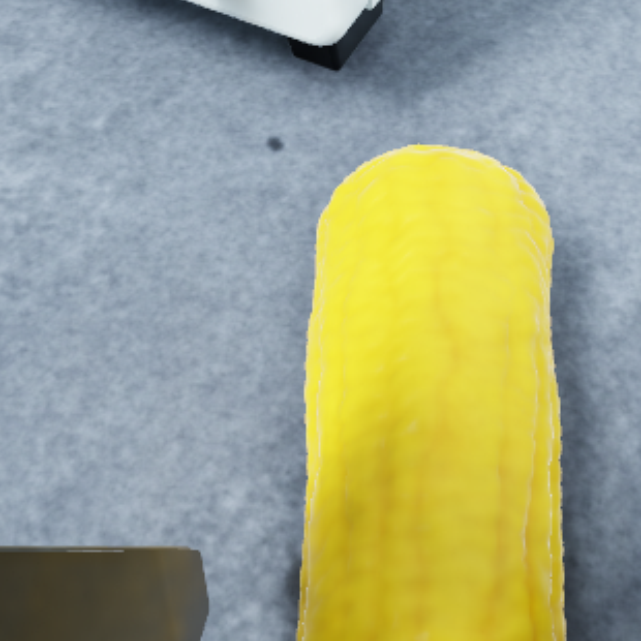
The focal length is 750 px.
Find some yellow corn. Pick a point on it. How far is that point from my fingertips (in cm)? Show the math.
Where the fingertips would meet: at (427, 576), depth: about 10.8 cm
Yellow corn: at (422, 340), depth: about 10.7 cm
Ahead = object depth - fingertip depth = 10.7 - 10.8 = -0.1 cm
Right of the fingertips: about -0.1 cm
Down from the fingertips: about -3.4 cm
Straight-line distance = sqrt(ahead^2 + right^2 + down^2) = sqrt((-0.1)^2 + (-0.1)^2 + (-3.4)^2) = 3.4 cm
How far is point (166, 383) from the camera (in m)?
0.148
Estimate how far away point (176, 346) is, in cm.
15.2
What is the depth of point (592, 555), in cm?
13.3
